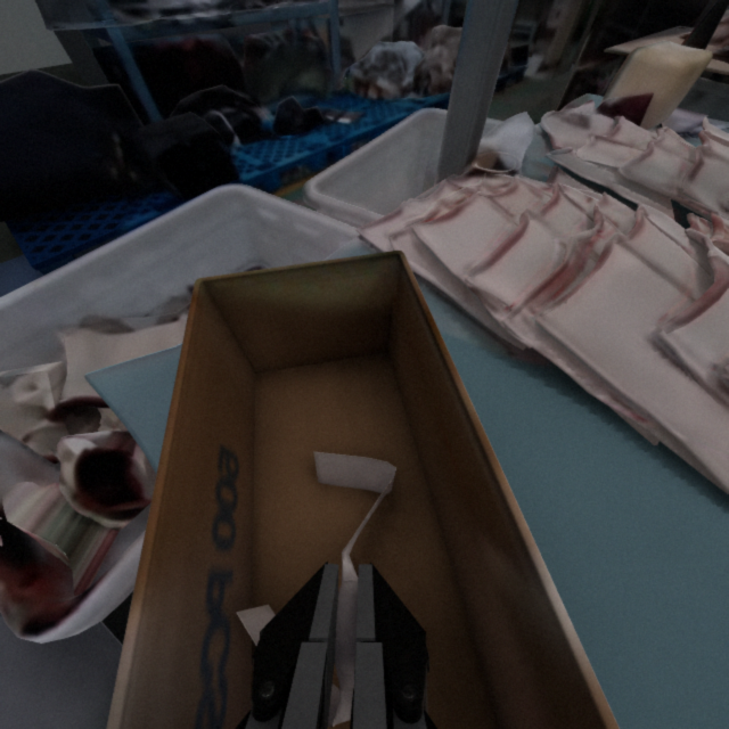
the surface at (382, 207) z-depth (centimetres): 119.4
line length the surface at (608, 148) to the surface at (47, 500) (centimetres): 106.8
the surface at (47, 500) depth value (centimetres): 42.5
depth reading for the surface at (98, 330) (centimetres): 69.3
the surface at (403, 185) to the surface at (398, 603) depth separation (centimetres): 116.3
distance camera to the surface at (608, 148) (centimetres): 47.0
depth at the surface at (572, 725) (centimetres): 8.6
